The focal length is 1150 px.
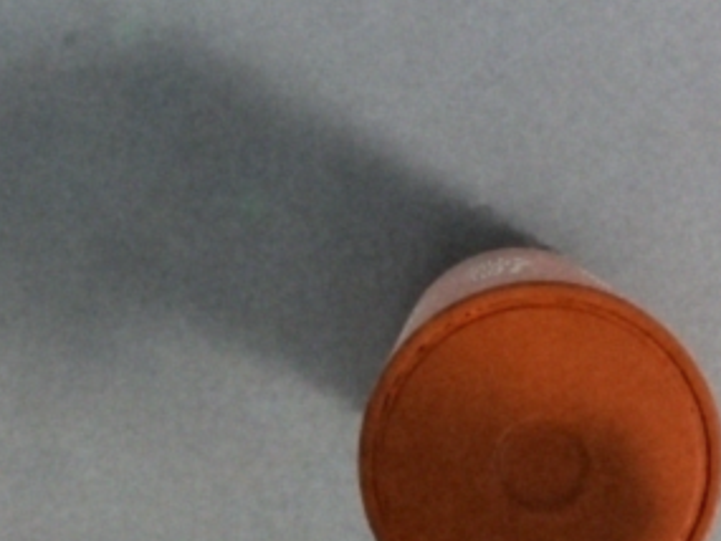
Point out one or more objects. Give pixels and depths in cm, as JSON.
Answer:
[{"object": "orange cylinder", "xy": [608, 491], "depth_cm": 14.2}]

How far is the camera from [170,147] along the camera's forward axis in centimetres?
22.7

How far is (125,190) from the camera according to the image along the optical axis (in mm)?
228

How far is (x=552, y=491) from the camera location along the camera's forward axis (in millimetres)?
144

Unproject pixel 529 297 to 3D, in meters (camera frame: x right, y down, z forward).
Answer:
(0.021, 0.003, 0.141)

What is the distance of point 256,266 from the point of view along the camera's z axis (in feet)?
0.74

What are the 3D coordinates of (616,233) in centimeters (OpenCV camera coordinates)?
(5.0, -0.7, 21.9)

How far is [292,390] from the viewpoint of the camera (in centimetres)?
22.8

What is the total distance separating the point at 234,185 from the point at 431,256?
0.132ft

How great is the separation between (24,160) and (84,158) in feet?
0.04

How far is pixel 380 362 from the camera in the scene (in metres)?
0.23

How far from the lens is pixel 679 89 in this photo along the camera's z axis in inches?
8.50

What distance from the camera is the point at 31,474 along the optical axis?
234 millimetres
